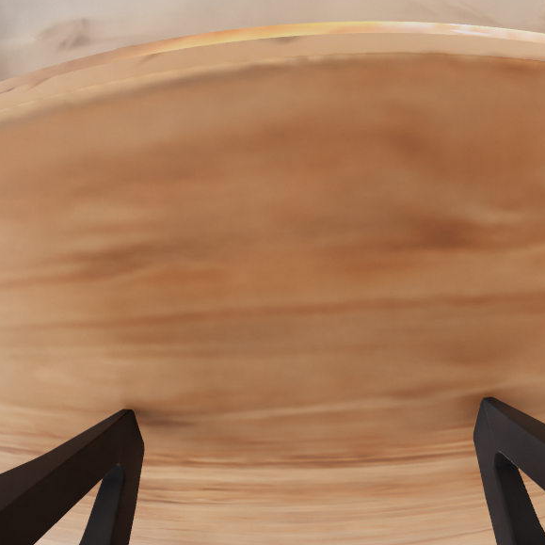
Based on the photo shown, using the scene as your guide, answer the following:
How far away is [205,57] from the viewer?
57mm

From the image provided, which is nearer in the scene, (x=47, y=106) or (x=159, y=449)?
(x=47, y=106)

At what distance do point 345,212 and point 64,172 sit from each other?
44 mm

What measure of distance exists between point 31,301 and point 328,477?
102 millimetres

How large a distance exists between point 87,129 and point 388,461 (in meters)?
0.118

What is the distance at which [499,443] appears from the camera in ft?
0.294

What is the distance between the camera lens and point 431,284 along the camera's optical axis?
0.077 metres

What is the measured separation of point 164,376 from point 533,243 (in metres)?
0.081

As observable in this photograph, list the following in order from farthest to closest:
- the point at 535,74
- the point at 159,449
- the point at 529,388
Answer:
the point at 159,449 > the point at 529,388 > the point at 535,74

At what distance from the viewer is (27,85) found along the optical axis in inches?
2.61

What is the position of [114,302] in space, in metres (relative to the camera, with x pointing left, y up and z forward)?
(0.030, -0.006, 0.083)

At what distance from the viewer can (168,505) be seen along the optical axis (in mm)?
159

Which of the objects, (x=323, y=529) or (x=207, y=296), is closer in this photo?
(x=207, y=296)

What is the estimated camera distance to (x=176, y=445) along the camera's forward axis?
122 mm

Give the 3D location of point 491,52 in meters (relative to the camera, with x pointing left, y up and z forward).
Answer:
(-0.029, 0.031, 0.052)

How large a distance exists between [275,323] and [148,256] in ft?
0.088

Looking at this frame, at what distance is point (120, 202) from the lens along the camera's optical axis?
0.068 meters

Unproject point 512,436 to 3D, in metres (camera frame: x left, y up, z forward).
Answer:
(-0.051, -0.035, 0.083)

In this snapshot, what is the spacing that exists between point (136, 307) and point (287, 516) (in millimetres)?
122

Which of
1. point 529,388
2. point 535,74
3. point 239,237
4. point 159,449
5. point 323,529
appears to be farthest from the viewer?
point 323,529

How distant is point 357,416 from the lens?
0.107m

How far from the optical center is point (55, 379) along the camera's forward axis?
103mm

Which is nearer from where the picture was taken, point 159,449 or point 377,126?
point 377,126
